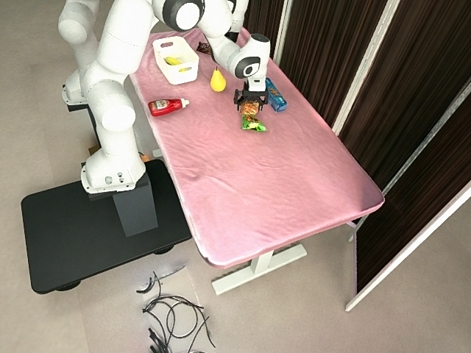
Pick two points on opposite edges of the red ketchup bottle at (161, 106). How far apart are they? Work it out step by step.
Physical span ≈ 14.5 cm
Opposite edges: (149, 109), (182, 103)
Apparent span = sqrt((182 - 149)^2 + (109 - 103)^2) = 34 px
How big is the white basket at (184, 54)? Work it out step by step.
Physical span ≈ 20.8 cm
Opposite edges: (157, 64), (197, 55)
Apparent span = sqrt((197 - 157)^2 + (64 - 55)^2) = 41 px
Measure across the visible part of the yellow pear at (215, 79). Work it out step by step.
Physical span ≈ 8.5 cm
Opposite edges: (212, 74), (222, 90)
Apparent span = sqrt((222 - 212)^2 + (90 - 74)^2) = 19 px
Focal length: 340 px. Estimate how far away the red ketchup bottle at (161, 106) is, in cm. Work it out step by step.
Distance from the camera = focal length * physical span / apparent span = 340 * 14.5 / 34 = 145.0 cm
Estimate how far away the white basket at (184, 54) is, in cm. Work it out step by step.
Distance from the camera = focal length * physical span / apparent span = 340 * 20.8 / 41 = 172.5 cm
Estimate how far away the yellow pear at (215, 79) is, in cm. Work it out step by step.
Distance from the camera = focal length * physical span / apparent span = 340 * 8.5 / 19 = 152.1 cm
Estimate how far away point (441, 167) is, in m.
1.163
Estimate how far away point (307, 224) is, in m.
1.178
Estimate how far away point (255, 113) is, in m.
1.510
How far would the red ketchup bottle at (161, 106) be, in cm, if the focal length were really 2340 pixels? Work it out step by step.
Distance from the camera = focal length * physical span / apparent span = 2340 * 14.5 / 34 = 997.9 cm
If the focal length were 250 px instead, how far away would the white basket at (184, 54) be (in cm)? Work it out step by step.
Distance from the camera = focal length * physical span / apparent span = 250 * 20.8 / 41 = 126.8 cm
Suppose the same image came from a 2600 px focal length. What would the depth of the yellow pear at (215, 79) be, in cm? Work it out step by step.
Distance from the camera = focal length * physical span / apparent span = 2600 * 8.5 / 19 = 1163.2 cm
